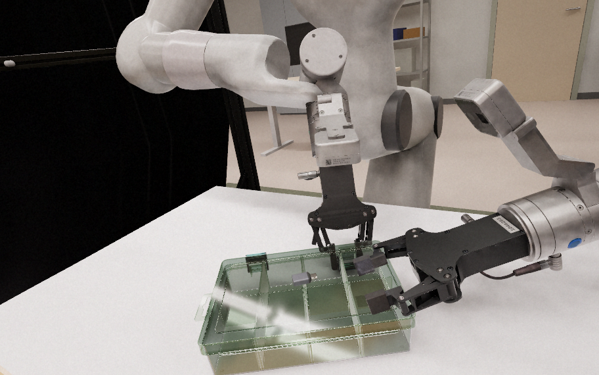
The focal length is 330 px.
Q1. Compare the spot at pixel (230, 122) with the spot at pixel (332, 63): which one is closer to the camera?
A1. The spot at pixel (332, 63), it seems.

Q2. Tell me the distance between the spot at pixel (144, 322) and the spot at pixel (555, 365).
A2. Estimated: 42.5cm.

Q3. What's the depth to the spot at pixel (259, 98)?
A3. It's about 47.4cm away.

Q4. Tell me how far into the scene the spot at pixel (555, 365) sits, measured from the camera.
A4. Approximately 28.1cm.

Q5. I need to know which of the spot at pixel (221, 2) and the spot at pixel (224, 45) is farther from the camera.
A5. The farther one is the spot at pixel (221, 2).

